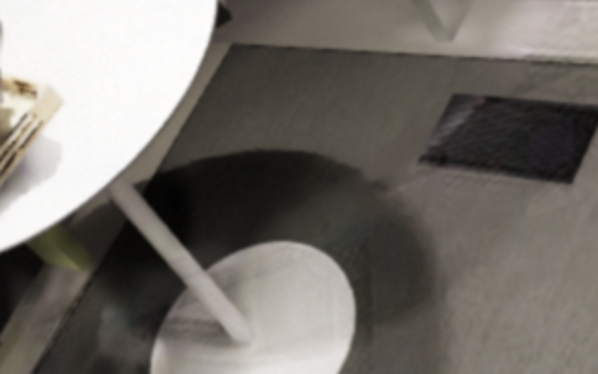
Input: I'd like the distance from the camera to the surface at x=588, y=74. Report lengths in m.
Output: 3.20 meters.
Input: What is the depth value of the surface at x=456, y=39 (m)?
Output: 3.48 meters.
Input: How far is the surface at x=452, y=135 from me, looking through this camera (m)?
Output: 3.29 meters.
Input: For this image, determine the depth of the surface at x=382, y=121. Report lengths in m.
Output: 3.44 meters.
Input: Is the surface at x=517, y=56 farther from the camera than the surface at x=113, y=160, or is it the other way around?
Output: The surface at x=517, y=56.
Input: What is the distance between the surface at x=588, y=74 and the surface at x=517, y=56, measured point to point (m)?
Output: 0.22 meters.
Input: If I'm looking through this camera, how far away is the surface at x=74, y=321 (m)?
Output: 3.53 meters.
Input: Based on this photo, what's the distance between the surface at x=382, y=121 and the surface at x=456, y=39 (m)?
Output: 0.31 meters.
